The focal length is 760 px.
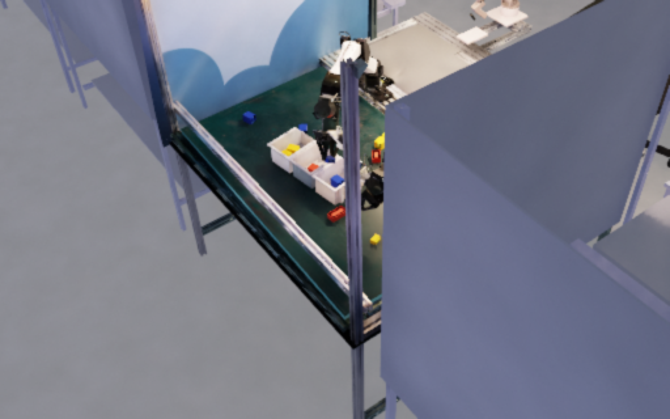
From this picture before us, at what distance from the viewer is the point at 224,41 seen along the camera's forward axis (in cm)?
296.0

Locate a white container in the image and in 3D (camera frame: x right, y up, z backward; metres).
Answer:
(312,156), at (-0.085, 0.196, -2.813)

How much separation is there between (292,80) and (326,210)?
791 mm

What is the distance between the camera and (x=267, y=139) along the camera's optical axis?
2.945m

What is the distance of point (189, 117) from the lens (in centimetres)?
292.3

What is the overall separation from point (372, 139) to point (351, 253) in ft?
3.090

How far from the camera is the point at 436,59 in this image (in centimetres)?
328.8

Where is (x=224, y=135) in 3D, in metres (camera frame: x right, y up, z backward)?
(-0.431, 0.288, -2.970)

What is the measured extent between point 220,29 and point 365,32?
0.761m

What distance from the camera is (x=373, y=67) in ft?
9.802

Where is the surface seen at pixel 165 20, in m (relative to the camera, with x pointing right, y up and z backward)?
(-0.610, 0.681, -2.746)

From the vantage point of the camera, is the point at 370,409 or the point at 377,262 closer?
the point at 377,262

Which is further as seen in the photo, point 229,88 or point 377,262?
point 229,88

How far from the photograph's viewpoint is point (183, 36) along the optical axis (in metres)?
2.834

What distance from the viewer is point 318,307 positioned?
96.97 inches

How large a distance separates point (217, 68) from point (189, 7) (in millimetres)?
312

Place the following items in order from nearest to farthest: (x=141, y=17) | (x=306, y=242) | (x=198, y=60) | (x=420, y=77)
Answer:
(x=306, y=242)
(x=141, y=17)
(x=198, y=60)
(x=420, y=77)

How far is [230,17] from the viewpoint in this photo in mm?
2913
